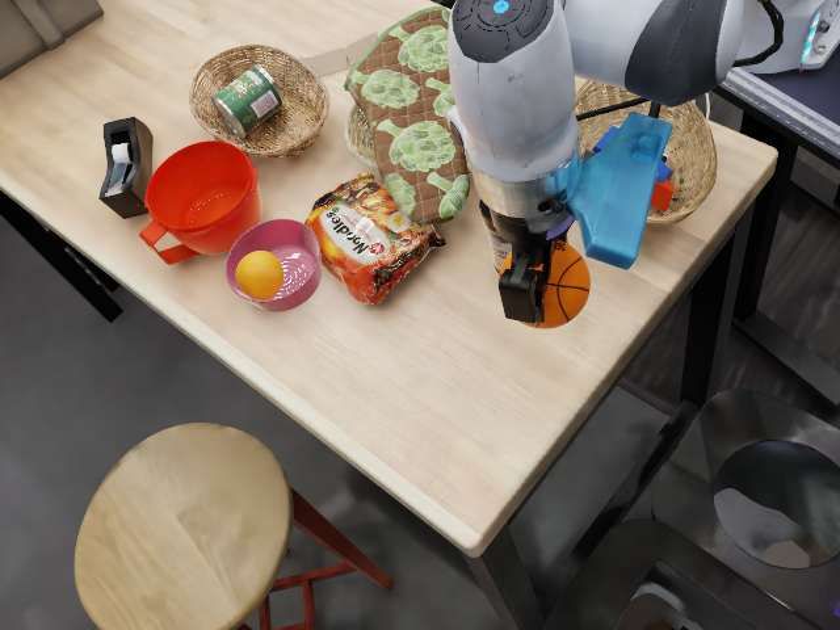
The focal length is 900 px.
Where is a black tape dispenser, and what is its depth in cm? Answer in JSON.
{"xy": [127, 167], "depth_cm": 123.5}
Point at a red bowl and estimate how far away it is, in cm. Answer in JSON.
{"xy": [218, 213], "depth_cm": 117.7}
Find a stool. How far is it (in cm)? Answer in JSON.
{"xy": [148, 519], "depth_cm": 135.1}
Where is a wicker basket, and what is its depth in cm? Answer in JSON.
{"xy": [322, 96], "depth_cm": 118.9}
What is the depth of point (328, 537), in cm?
155.3
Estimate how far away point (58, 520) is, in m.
2.15
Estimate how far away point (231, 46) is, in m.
1.34
